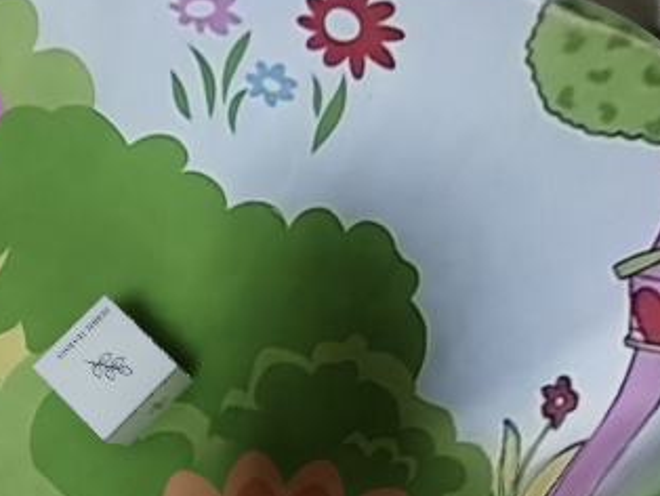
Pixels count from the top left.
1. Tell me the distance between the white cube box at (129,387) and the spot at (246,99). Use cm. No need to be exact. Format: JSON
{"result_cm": 13}
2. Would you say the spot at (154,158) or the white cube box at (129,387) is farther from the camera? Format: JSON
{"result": "spot at (154,158)"}
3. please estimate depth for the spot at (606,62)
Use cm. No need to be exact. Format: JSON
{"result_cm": 30}
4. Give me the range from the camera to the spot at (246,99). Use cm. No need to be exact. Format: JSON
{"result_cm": 32}
